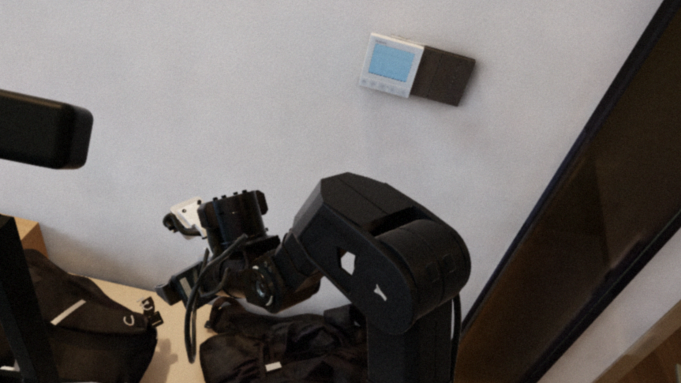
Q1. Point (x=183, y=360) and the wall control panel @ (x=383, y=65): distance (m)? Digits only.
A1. 0.818

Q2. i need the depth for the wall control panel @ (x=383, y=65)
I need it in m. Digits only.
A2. 0.757

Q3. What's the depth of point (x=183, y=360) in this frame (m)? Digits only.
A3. 1.101

